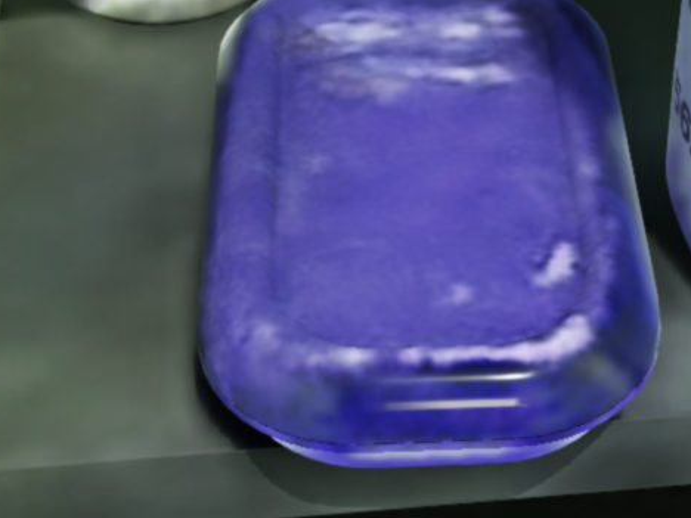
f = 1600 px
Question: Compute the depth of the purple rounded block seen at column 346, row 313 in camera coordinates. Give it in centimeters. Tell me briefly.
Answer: Around 23.0 centimeters.

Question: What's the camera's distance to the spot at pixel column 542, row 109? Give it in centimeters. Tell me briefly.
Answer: Its depth is about 26.3 centimeters.

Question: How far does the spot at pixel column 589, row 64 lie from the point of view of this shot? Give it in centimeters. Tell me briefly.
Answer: About 27.0 centimeters from the camera.

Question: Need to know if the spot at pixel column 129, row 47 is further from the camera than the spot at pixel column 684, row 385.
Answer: Yes

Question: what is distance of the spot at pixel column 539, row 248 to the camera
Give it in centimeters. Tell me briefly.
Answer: 23.9 centimeters.

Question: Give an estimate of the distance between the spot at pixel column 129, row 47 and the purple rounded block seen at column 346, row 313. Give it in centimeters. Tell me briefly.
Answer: ~10.5 centimeters

